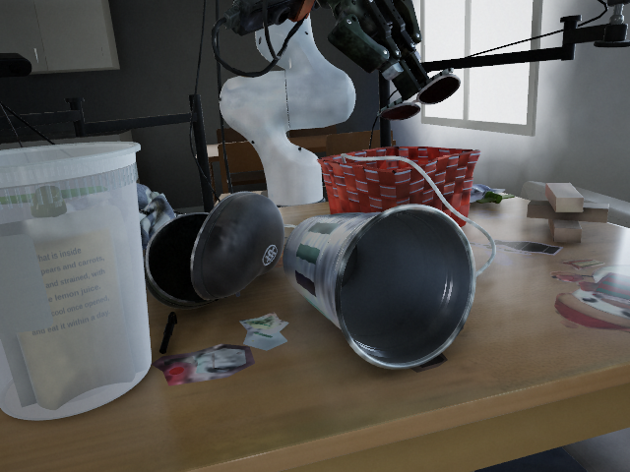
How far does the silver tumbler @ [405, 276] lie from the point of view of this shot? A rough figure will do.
0.35 meters.

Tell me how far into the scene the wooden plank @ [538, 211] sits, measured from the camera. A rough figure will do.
0.52 meters.

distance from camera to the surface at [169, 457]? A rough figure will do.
0.23 meters.

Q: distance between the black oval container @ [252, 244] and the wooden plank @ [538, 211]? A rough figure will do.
0.32 meters.

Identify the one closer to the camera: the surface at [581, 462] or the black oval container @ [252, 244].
The black oval container @ [252, 244].

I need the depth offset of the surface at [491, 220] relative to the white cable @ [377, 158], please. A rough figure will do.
0.11 meters.

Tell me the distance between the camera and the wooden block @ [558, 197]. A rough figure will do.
0.48 meters.

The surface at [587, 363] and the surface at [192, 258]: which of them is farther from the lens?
The surface at [192, 258].

